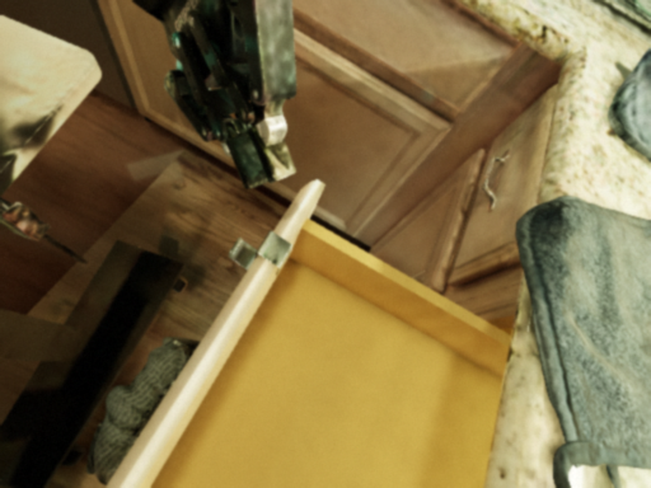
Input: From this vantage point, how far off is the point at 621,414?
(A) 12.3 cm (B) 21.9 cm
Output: B
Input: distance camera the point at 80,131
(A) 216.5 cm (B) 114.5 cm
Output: B
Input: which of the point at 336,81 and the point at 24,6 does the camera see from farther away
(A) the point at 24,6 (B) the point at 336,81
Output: A
